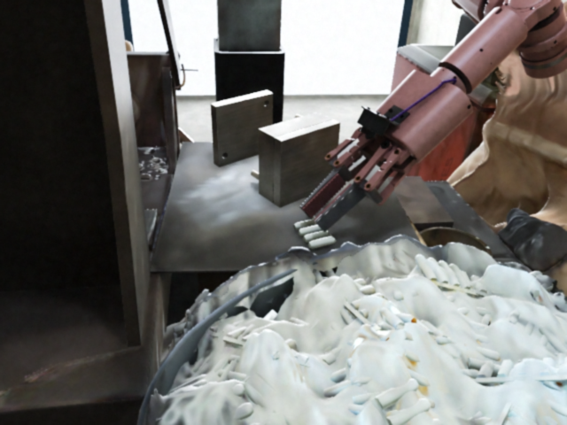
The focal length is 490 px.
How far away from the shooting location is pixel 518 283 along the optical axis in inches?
16.43

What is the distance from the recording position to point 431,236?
2.224ft

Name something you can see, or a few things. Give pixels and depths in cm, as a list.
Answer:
- mould plate (240, 122): 68.8 cm

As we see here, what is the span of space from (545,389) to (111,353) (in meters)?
0.33

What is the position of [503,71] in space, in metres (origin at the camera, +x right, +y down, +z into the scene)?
(0.370, -0.238, 0.821)

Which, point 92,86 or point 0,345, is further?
point 0,345

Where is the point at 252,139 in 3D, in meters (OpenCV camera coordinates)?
(-0.045, -0.107, 0.717)

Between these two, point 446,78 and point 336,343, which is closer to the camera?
point 336,343

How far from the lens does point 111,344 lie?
1.379ft

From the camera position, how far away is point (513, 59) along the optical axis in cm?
79.4

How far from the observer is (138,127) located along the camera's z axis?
0.76m

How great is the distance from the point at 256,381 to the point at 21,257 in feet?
0.90

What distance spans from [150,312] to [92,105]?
19.2 centimetres

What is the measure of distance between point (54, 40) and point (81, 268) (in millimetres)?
213

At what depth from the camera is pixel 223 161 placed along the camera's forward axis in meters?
0.70

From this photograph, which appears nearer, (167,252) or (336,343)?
(336,343)

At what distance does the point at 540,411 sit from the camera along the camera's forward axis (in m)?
0.30

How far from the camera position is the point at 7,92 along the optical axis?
1.238ft
